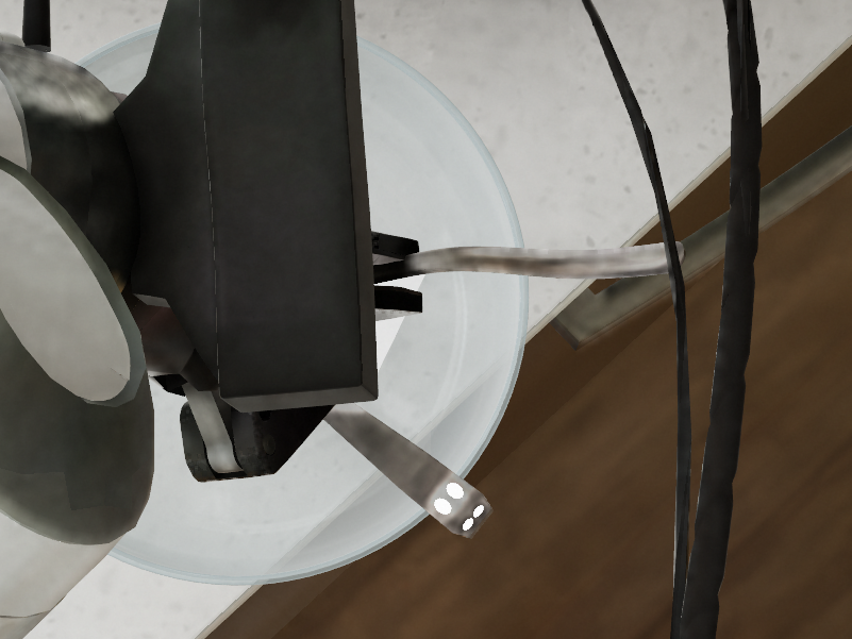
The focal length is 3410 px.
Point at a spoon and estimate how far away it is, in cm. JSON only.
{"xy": [377, 439], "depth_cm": 105.7}
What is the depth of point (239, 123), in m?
0.85
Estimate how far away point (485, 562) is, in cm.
202.2
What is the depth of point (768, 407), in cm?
203.1
